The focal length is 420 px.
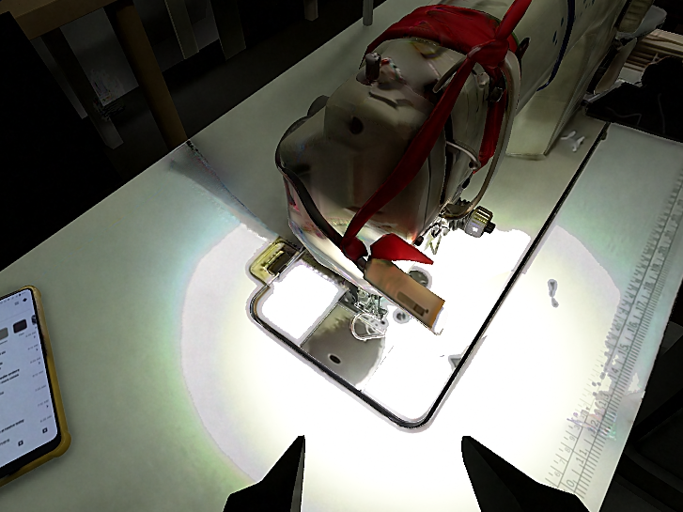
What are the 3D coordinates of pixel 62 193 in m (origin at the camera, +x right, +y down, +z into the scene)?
(-0.658, -0.146, 0.976)

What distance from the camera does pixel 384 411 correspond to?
1.067 ft

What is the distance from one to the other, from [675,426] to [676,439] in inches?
1.17

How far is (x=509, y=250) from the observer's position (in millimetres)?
406

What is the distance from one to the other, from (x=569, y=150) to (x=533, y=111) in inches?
3.35

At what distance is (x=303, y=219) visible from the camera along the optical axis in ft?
0.907

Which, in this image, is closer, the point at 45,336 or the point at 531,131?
the point at 45,336

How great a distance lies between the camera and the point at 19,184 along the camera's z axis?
0.886 metres

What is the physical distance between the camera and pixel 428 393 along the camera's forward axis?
0.327 m

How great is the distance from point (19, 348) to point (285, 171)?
0.286 metres

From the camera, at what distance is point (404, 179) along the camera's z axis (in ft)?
0.615

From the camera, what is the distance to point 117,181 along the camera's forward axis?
3.543 ft

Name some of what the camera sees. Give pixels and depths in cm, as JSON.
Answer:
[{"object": "sewing machine plate", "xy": [364, 361], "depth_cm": 34.3}, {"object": "dark fabric", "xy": [647, 101], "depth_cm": 51.7}]

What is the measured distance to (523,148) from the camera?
47.9 centimetres

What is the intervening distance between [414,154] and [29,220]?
106.4 centimetres

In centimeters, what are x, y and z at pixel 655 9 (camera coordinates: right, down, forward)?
(44.0, -34.5, 59.0)

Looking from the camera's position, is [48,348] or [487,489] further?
[48,348]

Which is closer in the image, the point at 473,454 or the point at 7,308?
the point at 473,454
